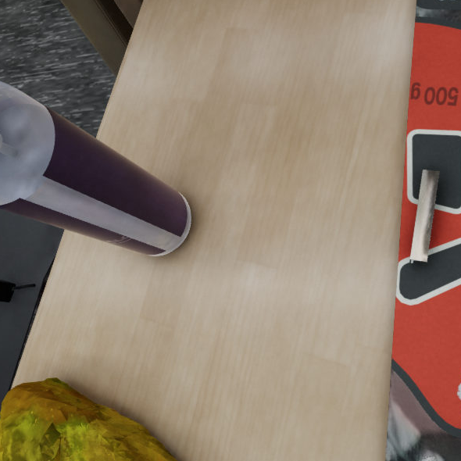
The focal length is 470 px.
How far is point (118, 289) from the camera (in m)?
0.300
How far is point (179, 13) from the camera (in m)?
0.338
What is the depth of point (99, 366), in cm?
29.1
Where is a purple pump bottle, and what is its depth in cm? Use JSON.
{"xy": [53, 176], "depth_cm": 17.9}
